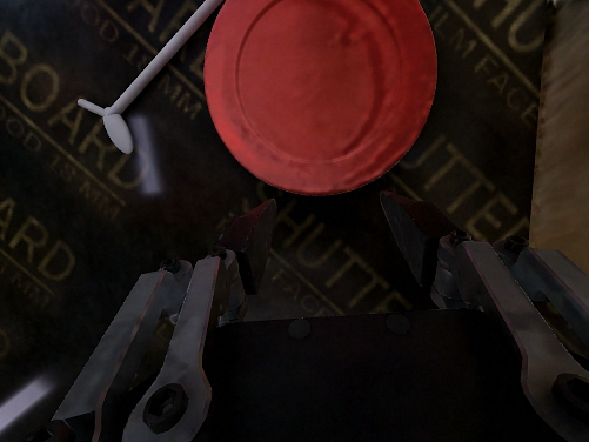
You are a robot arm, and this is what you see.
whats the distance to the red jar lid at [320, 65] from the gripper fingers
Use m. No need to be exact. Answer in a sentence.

The distance from the fingertips to the red jar lid at [320, 65] is 0.07 m.

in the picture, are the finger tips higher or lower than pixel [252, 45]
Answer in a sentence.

In the picture, the finger tips appear lower than pixel [252, 45].

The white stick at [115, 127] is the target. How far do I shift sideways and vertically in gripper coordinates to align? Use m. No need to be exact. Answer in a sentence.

Aligning the claw with the white stick at [115, 127] in the end effector's frame takes 0.14 m to the left and 0.03 m up.

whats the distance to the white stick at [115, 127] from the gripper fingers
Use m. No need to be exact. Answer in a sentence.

The distance from the fingertips to the white stick at [115, 127] is 0.14 m.

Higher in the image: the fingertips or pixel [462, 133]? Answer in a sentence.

Pixel [462, 133] is higher in the image.

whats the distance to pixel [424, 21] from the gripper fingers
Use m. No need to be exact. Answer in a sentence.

The distance from the fingertips to pixel [424, 21] is 0.10 m.

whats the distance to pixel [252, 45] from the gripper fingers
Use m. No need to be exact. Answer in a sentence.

The distance from the fingertips to pixel [252, 45] is 0.09 m.

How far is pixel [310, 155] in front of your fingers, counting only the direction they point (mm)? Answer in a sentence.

Along the gripper's pointing direction, pixel [310, 155] lies ahead of the fingertips by 9 mm.

